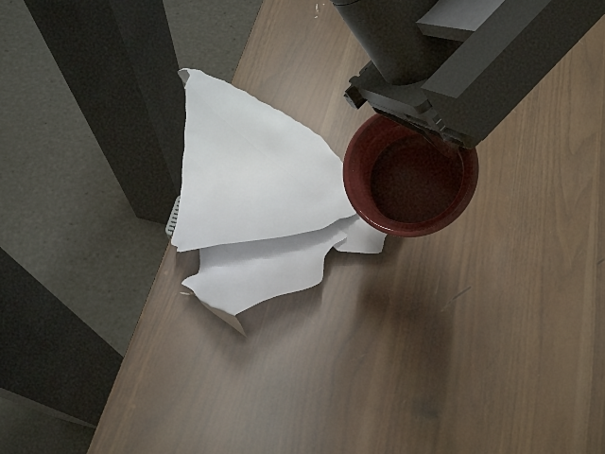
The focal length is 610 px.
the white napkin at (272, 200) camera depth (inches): 22.6
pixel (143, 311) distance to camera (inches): 21.7
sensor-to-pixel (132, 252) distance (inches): 59.2
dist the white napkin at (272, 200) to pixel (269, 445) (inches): 8.5
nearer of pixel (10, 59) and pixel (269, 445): pixel (269, 445)
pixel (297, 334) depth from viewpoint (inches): 21.5
